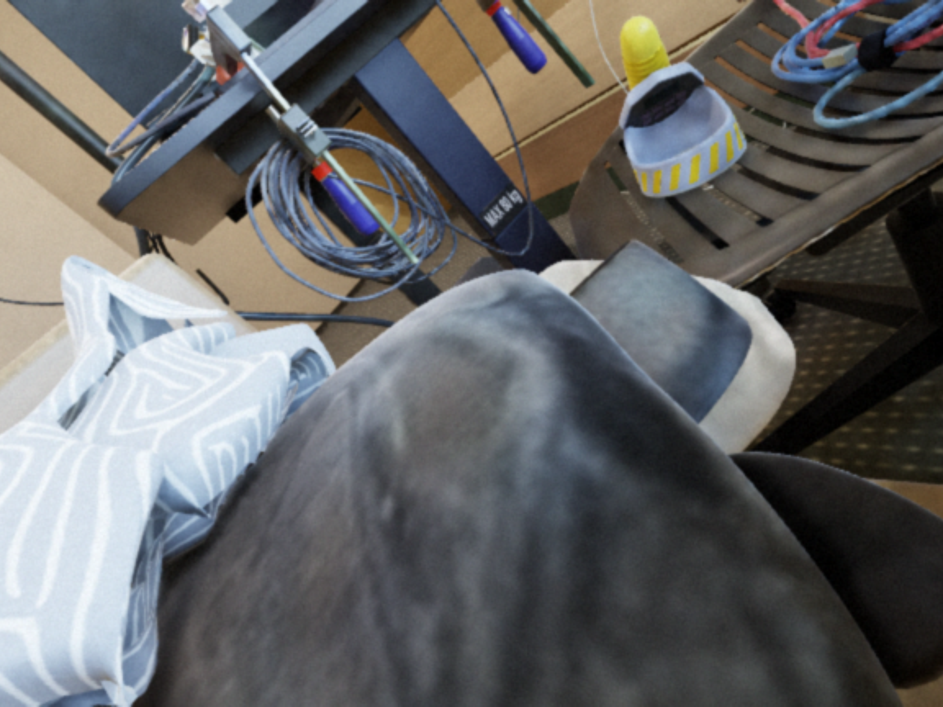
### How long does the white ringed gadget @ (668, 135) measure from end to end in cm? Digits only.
12.8

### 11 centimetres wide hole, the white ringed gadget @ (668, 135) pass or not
Yes.

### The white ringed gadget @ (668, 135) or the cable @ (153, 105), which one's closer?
white ringed gadget

